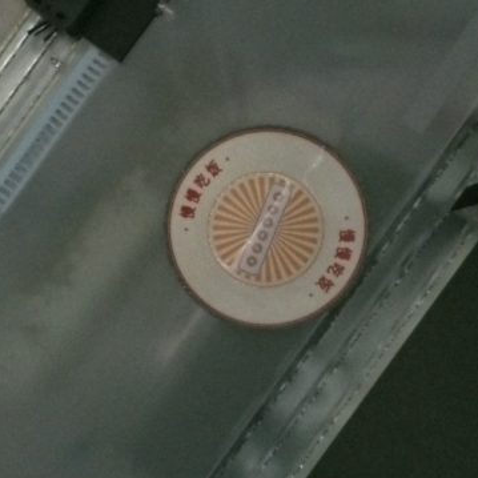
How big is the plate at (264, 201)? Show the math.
Physical span ≈ 19.8 cm
Opposite edges: (164, 227), (371, 227)
Span in pixels = 371 - 164 = 207 px
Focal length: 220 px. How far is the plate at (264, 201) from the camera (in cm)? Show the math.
Depth = focal length × physical span / span in pixels = 220 × 19.8 / 207 = 21.0 cm
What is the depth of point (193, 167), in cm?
21.3
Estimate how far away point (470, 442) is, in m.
0.93
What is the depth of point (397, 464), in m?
0.94
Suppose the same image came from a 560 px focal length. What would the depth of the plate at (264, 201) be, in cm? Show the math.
Depth = focal length × physical span / span in pixels = 560 × 19.8 / 207 = 53.6 cm
